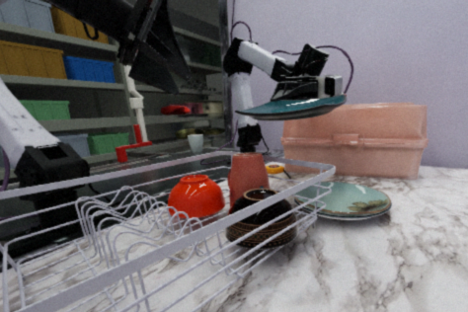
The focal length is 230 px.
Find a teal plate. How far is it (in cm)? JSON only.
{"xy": [323, 106], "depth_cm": 34.5}
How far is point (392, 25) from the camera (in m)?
0.826
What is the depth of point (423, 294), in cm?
26.4
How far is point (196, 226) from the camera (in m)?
0.442
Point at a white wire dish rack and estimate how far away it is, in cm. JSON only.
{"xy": [55, 302], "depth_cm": 12.5}
